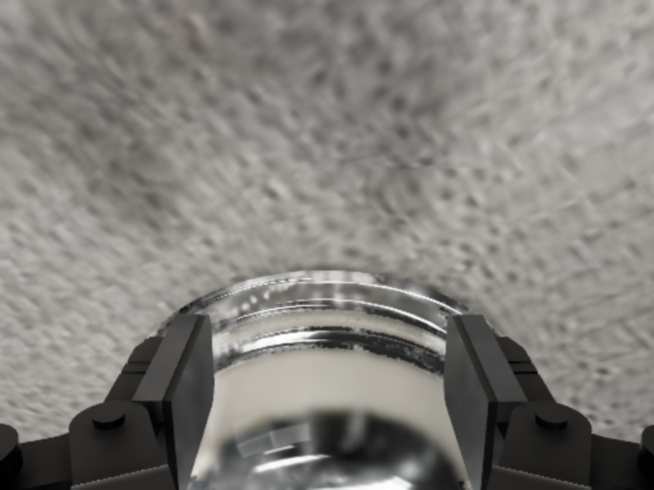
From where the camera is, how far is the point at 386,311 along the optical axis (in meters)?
0.19

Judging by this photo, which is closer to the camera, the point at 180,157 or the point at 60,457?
the point at 60,457

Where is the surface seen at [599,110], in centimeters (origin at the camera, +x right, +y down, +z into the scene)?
(6.3, -3.1, 16.0)

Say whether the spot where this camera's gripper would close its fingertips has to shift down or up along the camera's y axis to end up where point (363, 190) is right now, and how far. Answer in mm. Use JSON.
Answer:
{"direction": "up", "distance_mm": 39}

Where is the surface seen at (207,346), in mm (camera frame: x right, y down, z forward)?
(-25, 22, 148)

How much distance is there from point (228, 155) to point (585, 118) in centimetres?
8.4

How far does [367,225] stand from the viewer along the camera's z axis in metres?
0.18

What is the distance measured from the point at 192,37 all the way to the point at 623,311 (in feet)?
0.46

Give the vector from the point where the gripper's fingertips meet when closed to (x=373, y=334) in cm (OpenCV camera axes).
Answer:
(1.2, -0.1, 3.9)

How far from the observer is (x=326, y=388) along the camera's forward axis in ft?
0.59

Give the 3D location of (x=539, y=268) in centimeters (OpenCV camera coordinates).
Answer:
(5.8, 0.6, 18.9)

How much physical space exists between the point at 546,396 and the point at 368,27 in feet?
0.27

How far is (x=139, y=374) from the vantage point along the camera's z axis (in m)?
0.13

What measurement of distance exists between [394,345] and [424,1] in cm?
9.0

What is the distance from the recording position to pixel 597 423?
0.23 metres

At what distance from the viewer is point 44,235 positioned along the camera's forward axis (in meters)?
0.18

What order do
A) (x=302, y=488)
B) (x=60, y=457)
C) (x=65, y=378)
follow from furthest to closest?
(x=65, y=378) > (x=302, y=488) > (x=60, y=457)

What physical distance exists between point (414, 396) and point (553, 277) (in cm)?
5.0

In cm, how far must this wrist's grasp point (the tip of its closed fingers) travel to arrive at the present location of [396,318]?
4.7

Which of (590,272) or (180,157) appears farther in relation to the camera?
(590,272)

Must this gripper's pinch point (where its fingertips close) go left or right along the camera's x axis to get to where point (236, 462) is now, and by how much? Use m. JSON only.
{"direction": "left", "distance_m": 0.023}

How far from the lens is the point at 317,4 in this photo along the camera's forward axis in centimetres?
14.6

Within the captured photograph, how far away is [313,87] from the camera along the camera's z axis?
0.16 m

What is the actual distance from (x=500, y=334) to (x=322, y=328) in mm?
53

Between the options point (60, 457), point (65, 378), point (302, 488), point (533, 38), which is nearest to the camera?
point (60, 457)

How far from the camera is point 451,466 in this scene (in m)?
0.18

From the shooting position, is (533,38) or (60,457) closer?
(60,457)
